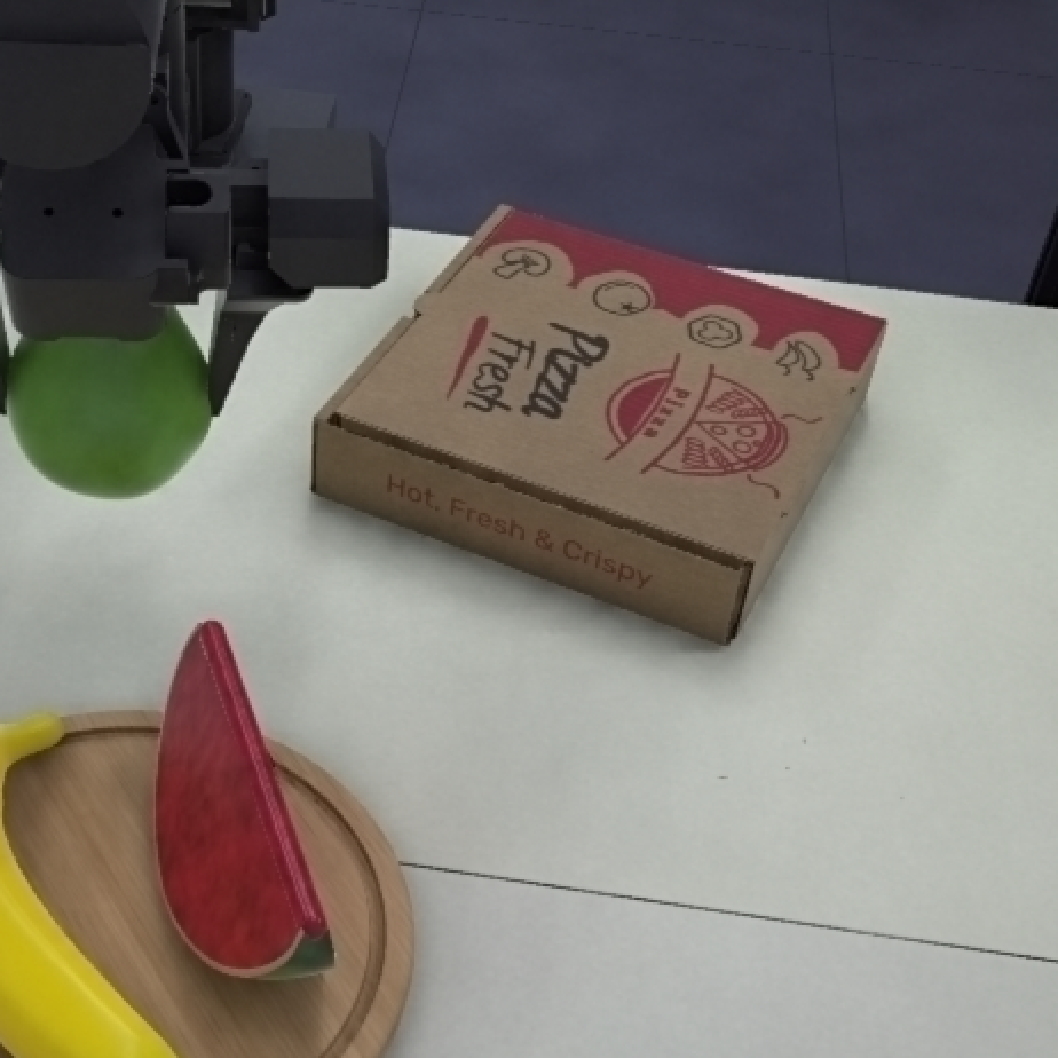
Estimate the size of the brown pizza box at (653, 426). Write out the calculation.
Actual size ≈ 18.5 cm
Edges: (391, 329), (817, 487)
Size in pixels = √((817 − 391)² + (487 − 329)²) = 454 px
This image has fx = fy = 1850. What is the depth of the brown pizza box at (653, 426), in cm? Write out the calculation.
Distance from the camera = focal length × actual size / size in pixels = 1850 × 18.5 / 454 = 75.4 cm
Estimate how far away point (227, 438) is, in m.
0.786
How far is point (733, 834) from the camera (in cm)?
64.4
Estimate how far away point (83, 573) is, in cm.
72.4
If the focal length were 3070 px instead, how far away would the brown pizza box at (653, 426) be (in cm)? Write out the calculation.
Distance from the camera = focal length × actual size / size in pixels = 3070 × 18.5 / 454 = 125.1 cm
